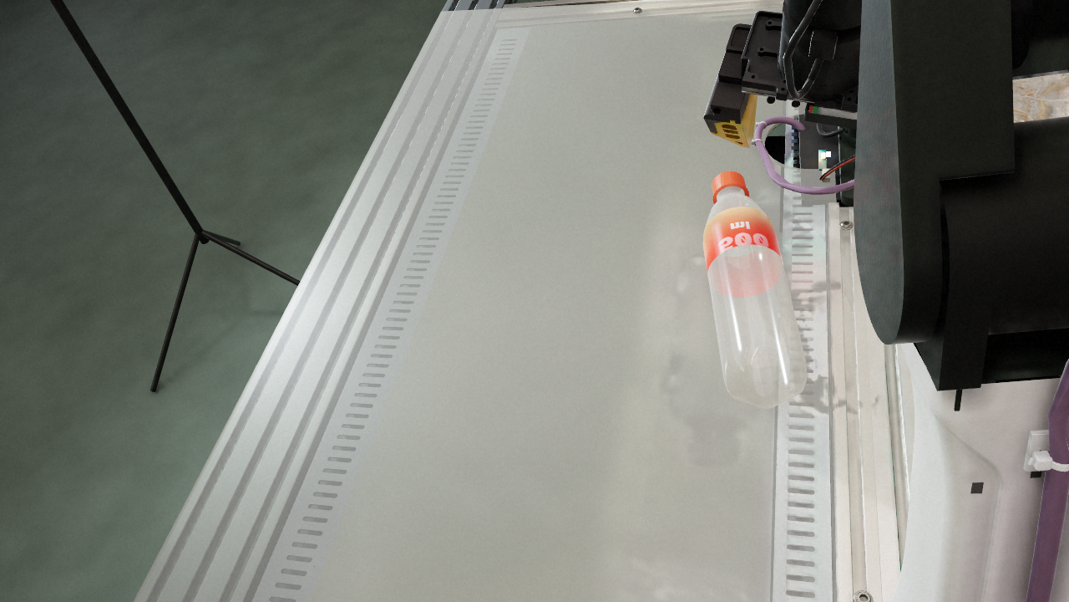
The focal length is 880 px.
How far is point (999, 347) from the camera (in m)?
0.271
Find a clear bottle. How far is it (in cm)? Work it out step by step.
Location: (763, 310)
Opposite edges: (712, 303), (789, 290)
Size in pixels = √((789 − 712)² + (303 − 290)²) = 78 px
Actual size ≈ 6.0 cm
Distance from the camera = focal length × actual size ÷ size in pixels = 880 × 6.0 ÷ 78 = 67.7 cm
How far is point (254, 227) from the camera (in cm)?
227.2
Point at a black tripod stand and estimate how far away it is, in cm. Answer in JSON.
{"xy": [172, 186], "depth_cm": 176.6}
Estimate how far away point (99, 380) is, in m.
1.983
